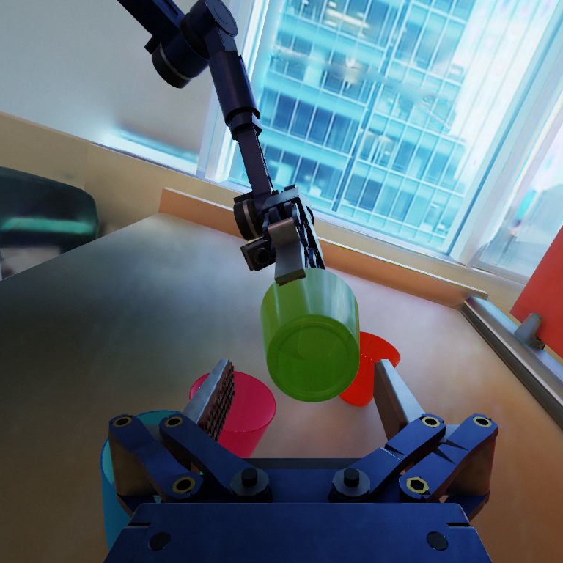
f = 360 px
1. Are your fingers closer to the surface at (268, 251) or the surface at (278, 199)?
That's the surface at (268, 251).
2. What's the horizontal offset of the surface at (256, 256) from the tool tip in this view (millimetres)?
Approximately 48 millimetres to the left.
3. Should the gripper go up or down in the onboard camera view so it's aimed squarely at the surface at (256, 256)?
Needs to go up.
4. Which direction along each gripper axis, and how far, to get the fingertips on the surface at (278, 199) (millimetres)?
It's 29 millimetres to the left, 93 millimetres up and 199 millimetres forward.
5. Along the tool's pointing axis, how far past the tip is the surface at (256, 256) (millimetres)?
The surface at (256, 256): 155 millimetres.
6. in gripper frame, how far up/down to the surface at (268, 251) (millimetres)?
For the arm to point straight at the surface at (268, 251), its up/down shift in the tool frame is 44 millimetres up.
